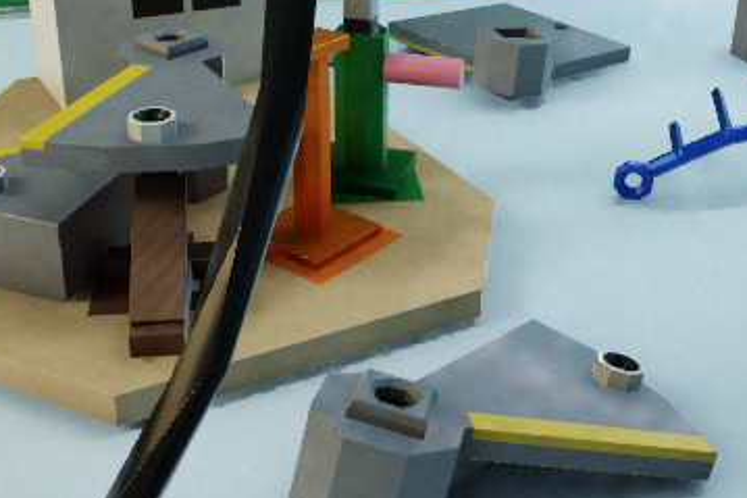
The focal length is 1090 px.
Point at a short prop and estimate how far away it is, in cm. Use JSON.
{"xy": [165, 307], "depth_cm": 32.8}
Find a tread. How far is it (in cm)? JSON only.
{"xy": [481, 409], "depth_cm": 28.7}
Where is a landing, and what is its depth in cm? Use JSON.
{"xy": [537, 42], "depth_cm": 54.7}
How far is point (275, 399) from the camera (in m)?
0.330
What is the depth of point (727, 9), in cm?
73.8
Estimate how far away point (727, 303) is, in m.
0.389
